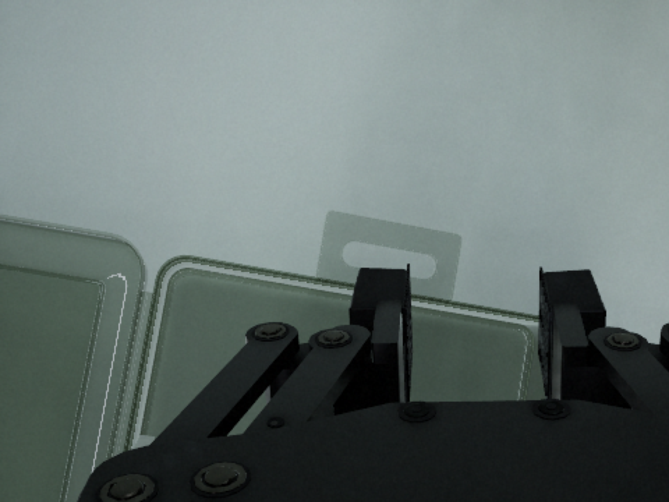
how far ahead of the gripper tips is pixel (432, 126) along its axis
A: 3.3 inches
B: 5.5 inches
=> B
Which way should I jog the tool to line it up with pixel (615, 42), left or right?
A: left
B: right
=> B
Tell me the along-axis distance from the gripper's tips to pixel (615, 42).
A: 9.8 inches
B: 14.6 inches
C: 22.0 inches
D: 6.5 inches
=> D
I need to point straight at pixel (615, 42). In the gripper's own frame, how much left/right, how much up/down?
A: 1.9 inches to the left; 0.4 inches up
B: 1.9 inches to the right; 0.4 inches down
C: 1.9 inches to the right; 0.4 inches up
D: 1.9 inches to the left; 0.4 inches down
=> C
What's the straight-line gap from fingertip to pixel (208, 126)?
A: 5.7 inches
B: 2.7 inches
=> A
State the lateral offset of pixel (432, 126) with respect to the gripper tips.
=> 0.4 inches to the left.
